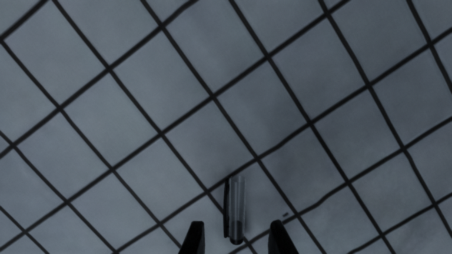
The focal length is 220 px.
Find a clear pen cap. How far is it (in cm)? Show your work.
Location: (236, 205)
Edges: (232, 243), (235, 175)
Size in pixels = √((235 - 232)² + (243 - 175)²) = 68 px
Real size ≈ 4.3 cm
Distance from the camera = focal length × real size / size in pixels = 220 × 4.3 / 68 = 13.9 cm
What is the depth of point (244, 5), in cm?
11.8
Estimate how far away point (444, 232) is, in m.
0.147
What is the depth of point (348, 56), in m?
0.122
